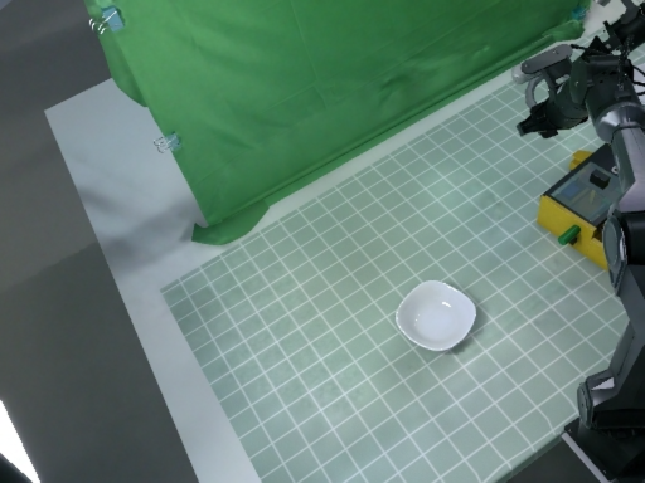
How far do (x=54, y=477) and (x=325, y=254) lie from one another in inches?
48.54

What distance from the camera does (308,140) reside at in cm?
126.8

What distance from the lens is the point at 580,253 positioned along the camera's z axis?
1095mm

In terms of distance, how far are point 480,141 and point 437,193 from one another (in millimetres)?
169

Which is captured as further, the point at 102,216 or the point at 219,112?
the point at 102,216

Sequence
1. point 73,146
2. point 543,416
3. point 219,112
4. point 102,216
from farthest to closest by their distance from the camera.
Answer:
point 73,146 > point 102,216 > point 219,112 > point 543,416

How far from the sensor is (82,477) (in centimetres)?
179.9

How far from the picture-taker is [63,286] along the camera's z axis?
2.251m

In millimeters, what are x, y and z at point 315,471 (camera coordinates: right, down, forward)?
(-11, 364, 950)

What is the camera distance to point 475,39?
133.6 centimetres

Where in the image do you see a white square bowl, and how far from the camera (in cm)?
[430, 323], 106.0 cm

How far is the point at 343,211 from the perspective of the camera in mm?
1251

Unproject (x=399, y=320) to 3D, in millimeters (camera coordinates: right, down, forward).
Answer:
(135, 137, 1045)

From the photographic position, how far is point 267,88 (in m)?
1.126

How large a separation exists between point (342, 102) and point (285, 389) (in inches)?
23.35

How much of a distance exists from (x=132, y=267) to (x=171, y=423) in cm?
77.7

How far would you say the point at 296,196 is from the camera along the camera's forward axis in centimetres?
129.9

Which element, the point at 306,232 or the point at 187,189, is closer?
the point at 306,232
